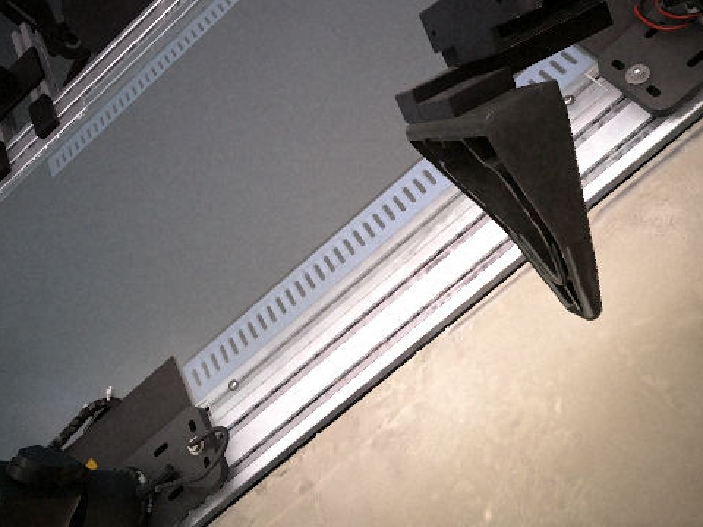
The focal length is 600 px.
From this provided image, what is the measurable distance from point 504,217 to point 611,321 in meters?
0.23

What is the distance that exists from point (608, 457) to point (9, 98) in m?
0.88

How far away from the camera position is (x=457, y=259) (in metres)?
0.45

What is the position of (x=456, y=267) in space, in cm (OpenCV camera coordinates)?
(7.9, 0.3, 44.7)

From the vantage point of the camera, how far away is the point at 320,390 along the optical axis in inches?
18.40

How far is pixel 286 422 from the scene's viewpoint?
474mm

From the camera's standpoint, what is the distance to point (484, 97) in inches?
5.95

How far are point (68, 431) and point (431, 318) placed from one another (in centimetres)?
35.2

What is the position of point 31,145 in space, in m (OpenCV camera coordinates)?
(-0.415, -0.154, 0.818)

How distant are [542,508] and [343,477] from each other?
14.1 cm

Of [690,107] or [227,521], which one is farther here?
[227,521]

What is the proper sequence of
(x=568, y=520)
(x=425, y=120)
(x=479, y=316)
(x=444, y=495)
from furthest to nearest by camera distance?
(x=479, y=316) → (x=444, y=495) → (x=568, y=520) → (x=425, y=120)

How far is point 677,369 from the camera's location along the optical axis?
34.8cm

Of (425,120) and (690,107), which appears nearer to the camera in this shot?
(425,120)

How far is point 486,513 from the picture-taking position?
37.4 centimetres

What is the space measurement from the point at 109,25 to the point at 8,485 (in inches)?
49.56

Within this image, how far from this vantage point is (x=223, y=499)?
47.6cm

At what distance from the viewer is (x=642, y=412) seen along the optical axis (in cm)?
35.0

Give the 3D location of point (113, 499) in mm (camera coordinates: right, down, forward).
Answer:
(-177, 177, 464)

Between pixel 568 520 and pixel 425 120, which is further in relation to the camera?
pixel 568 520

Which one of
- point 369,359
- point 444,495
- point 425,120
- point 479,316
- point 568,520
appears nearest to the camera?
point 425,120

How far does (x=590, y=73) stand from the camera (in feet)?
1.47
